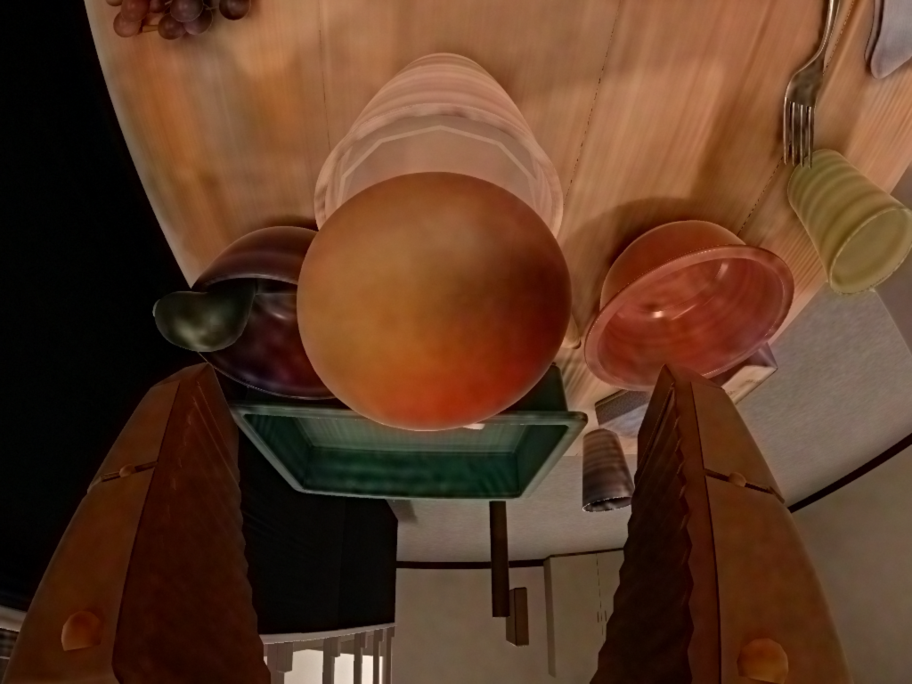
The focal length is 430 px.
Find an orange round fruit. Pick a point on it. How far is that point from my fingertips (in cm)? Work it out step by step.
Where the fingertips would meet: at (432, 395), depth ≈ 10.0 cm
Orange round fruit: at (460, 304), depth ≈ 8.7 cm
Ahead = object depth − fingertip depth = 8.7 − 10.0 = -1.3 cm
Right of the fingertips ≈ 0.6 cm
Down from the fingertips ≈ -2.0 cm
Distance = √(ahead² + right² + down²) = √((-1.3)² + 0.6² + (-2.0)²) = 2.5 cm
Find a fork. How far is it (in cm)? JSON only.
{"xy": [810, 78], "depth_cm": 16.4}
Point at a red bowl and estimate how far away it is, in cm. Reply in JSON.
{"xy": [663, 307], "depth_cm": 33.8}
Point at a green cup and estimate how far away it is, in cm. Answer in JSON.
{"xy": [859, 257], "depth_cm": 21.2}
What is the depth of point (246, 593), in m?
0.07
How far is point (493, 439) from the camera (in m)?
0.57
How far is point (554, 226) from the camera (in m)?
0.14
